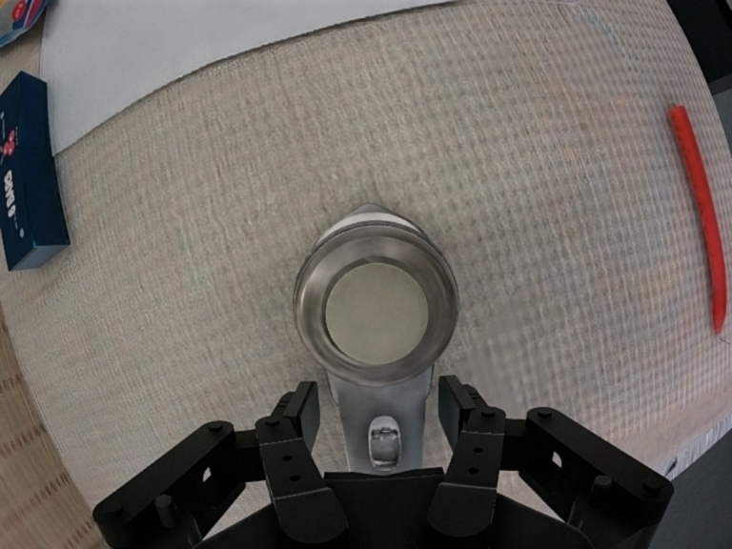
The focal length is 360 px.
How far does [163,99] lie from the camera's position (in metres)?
0.199

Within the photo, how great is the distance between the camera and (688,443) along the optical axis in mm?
218

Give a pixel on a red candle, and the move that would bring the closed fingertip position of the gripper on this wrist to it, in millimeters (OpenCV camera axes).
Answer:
[712, 234], offset (274, -88, 40)

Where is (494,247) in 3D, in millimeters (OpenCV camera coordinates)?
(78, -16, 206)

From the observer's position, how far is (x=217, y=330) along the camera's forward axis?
0.212 m

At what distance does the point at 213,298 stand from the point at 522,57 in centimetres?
25.9

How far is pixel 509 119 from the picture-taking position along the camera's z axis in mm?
198

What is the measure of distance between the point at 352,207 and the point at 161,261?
0.426 feet

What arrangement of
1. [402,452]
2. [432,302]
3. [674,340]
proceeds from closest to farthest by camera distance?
[432,302]
[402,452]
[674,340]

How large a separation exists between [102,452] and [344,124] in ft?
1.074

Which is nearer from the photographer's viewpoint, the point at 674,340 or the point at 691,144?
the point at 691,144

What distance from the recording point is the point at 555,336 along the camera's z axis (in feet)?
0.689

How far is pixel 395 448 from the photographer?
0.122 metres

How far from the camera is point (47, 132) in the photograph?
0.194m

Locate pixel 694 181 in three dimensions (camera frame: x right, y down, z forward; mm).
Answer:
(261, -74, 191)

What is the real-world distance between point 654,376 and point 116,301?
413 mm

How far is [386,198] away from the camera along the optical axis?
204 millimetres

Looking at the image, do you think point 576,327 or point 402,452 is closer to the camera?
point 402,452
